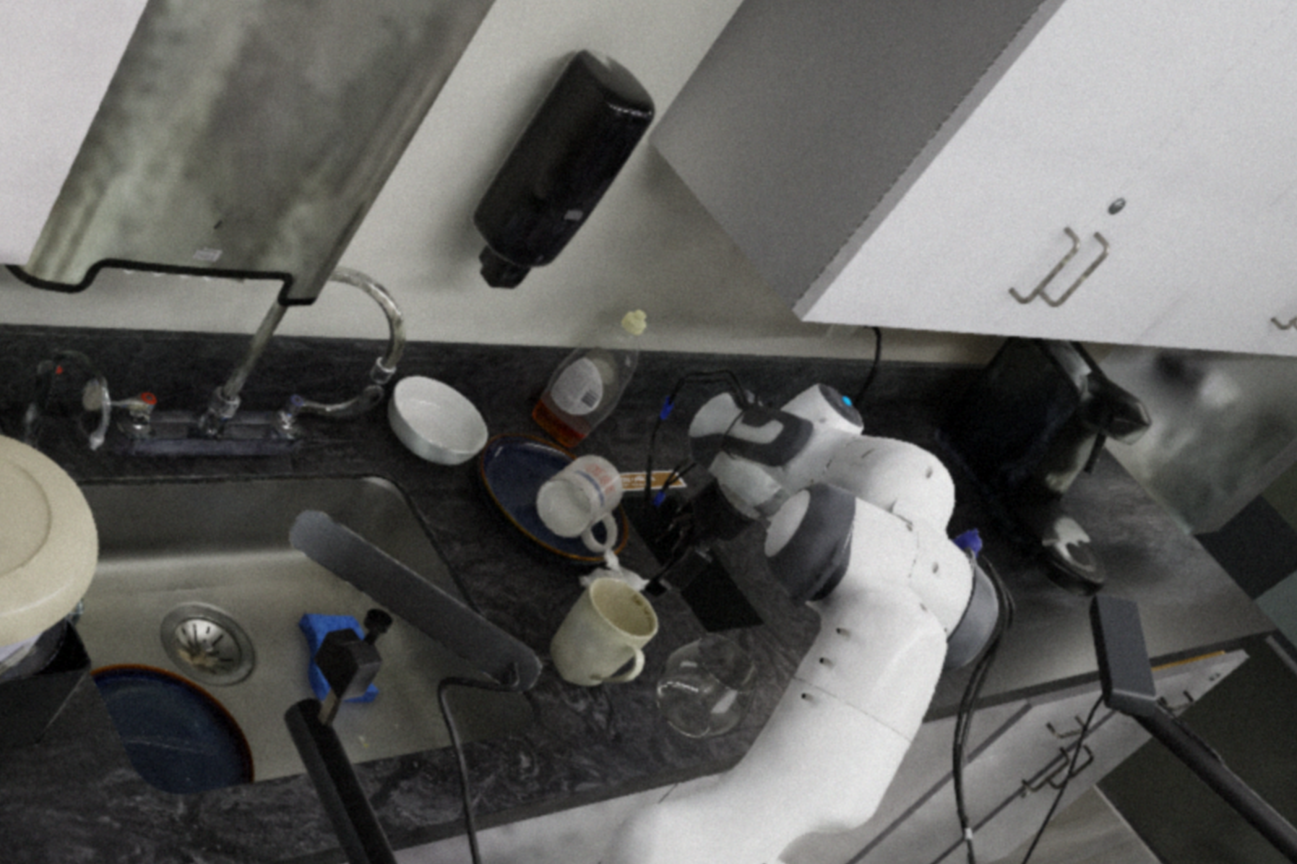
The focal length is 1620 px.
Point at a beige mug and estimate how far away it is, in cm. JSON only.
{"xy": [593, 624], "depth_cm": 185.5}
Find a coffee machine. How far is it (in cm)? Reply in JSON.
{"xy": [1051, 439], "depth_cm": 278.9}
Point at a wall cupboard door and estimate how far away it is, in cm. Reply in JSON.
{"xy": [1148, 46], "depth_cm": 175.6}
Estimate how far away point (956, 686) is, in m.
2.372
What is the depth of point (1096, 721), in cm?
290.9
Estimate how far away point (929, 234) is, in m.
1.834
